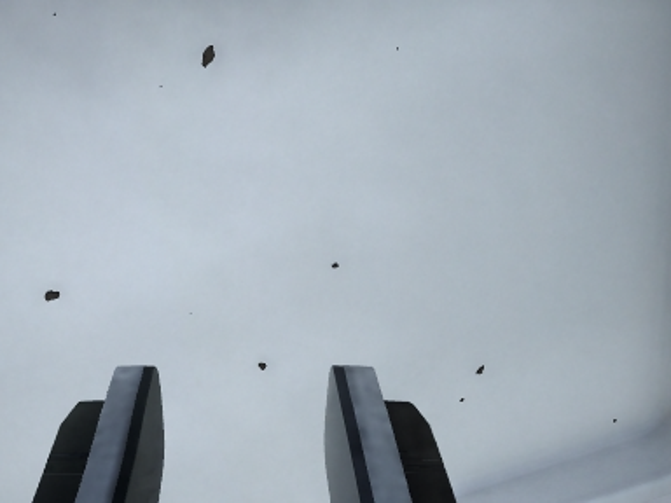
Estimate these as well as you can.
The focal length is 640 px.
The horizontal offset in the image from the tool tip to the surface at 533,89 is 9.6 centimeters right.
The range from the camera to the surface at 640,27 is 21.2 centimeters.
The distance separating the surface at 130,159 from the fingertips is 11.7 centimeters.
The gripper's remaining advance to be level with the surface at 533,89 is 13.2 centimeters.
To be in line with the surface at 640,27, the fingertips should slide 13.0 centimeters right.
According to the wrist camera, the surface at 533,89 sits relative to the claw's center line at 2.2 centimeters up.
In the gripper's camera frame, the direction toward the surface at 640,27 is up.
